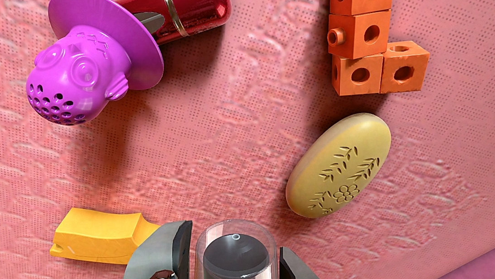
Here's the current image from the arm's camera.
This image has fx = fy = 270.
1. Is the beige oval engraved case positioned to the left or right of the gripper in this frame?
right
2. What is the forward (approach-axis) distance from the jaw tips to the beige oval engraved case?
1 centimetre
